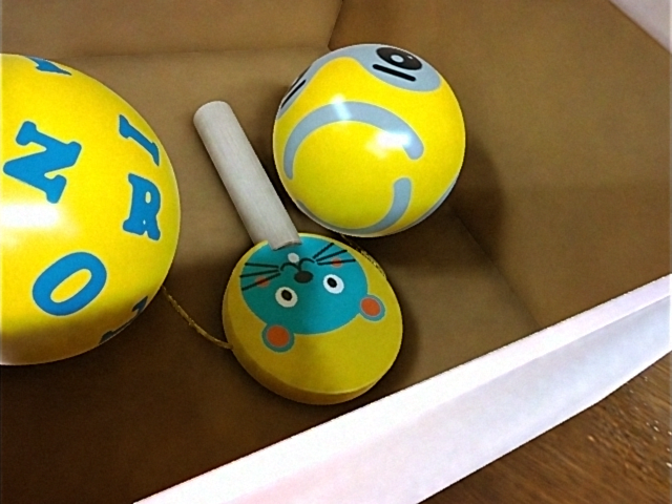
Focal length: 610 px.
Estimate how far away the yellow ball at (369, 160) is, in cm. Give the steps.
True size ≈ 5.5 cm
Edge pixels: (369, 44), (369, 237)
Apparent size = 237 − 44 = 193 px
Depth = focal length × true size / apparent size = 610 × 5.5 / 193 = 17.4 cm
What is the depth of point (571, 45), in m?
0.172
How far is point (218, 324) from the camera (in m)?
0.166
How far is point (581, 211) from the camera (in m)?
0.181
